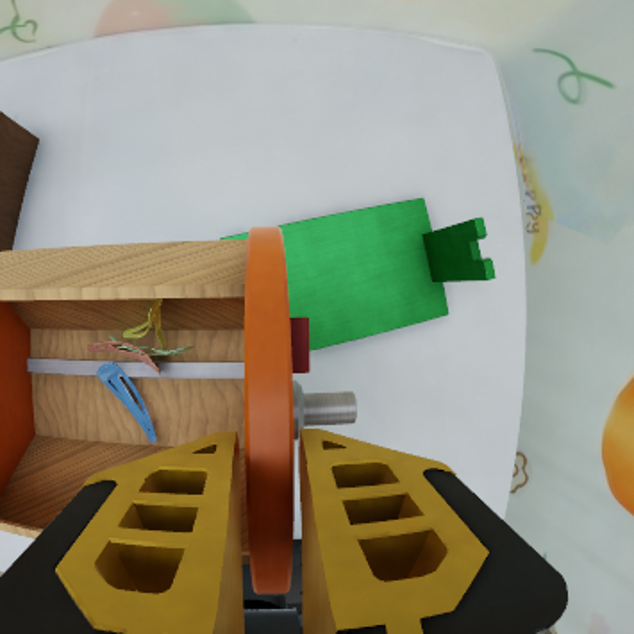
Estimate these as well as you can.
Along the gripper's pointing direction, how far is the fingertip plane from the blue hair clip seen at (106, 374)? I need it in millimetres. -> 86 millimetres forward.
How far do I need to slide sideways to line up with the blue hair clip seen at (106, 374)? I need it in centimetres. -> For the blue hair clip seen at (106, 374): 7.8 centimetres to the left.
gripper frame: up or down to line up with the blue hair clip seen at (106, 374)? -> In the tool frame, pointing straight at the blue hair clip seen at (106, 374) requires the gripper to move down.
